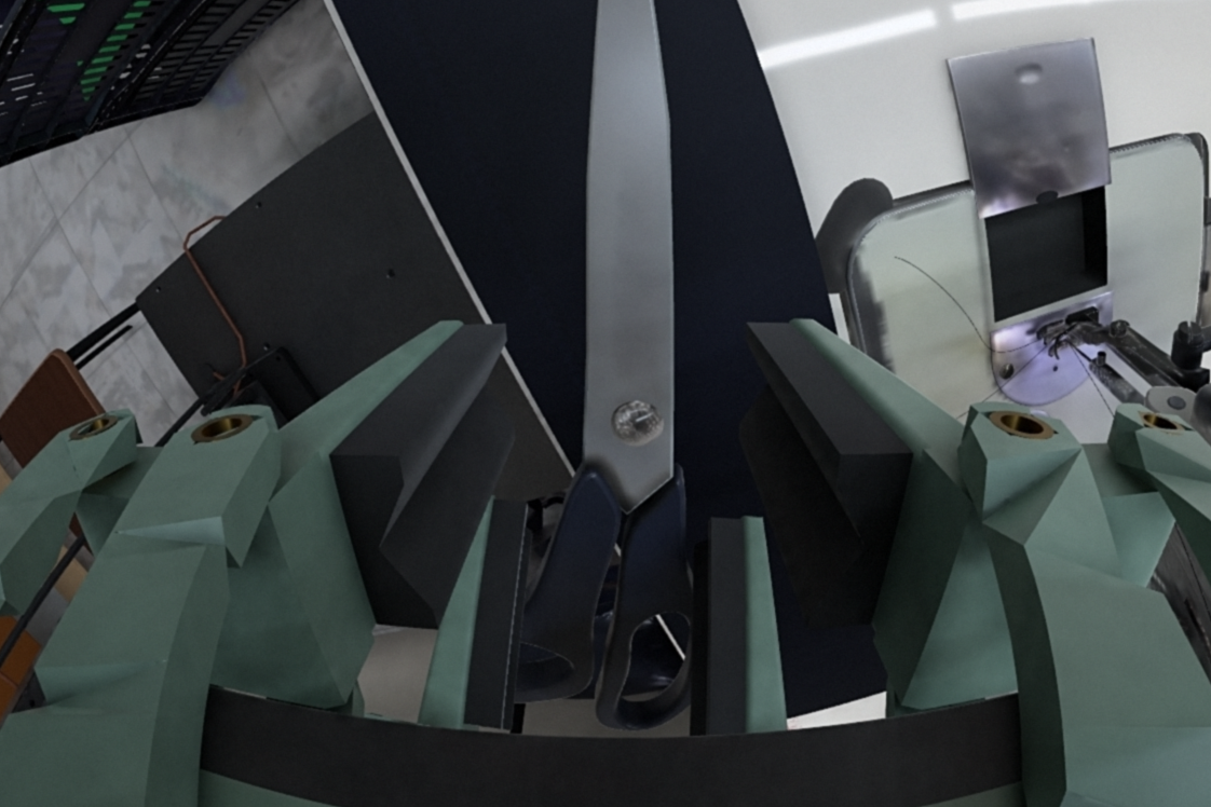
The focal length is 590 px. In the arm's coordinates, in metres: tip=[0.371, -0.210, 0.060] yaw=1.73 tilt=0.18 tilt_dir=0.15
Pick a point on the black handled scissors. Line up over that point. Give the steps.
Black handled scissors: pixel (637, 132)
Going straight down, the gripper lands at: (627, 345)
Gap right in the picture ~ 0.002 m
Gap up in the picture ~ 0.040 m
Picture right, in the arm's axes = (cos(yaw), sin(yaw)) = (cos(1.73), sin(1.73)) = (-0.159, 0.987)
Picture up, in the arm's axes = (-sin(yaw), cos(yaw)) = (-0.987, -0.159)
Move = gap right * picture right + gap up * picture up = 0.002 * (-0.159, 0.987) + 0.040 * (-0.987, -0.159) = (-0.040, -0.004) m
Target = tip + move = (0.371, -0.210) + (-0.040, -0.004) = (0.331, -0.214) m
Length of the move = sqrt((-0.040)**2 + (-0.004)**2) = 0.040 m
Lined up before moving (within 0.02 m)? 0.040 >= 0.02, so no
